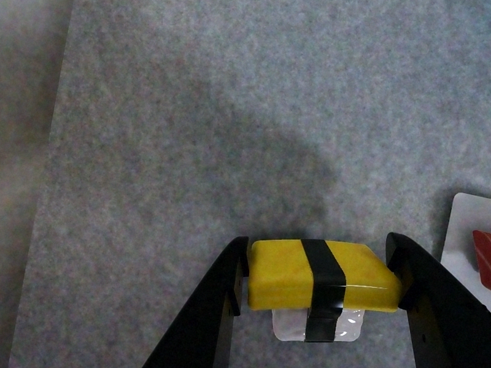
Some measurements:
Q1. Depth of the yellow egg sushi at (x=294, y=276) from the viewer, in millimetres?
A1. About 51 mm

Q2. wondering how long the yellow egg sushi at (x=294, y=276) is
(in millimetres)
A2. About 41 mm

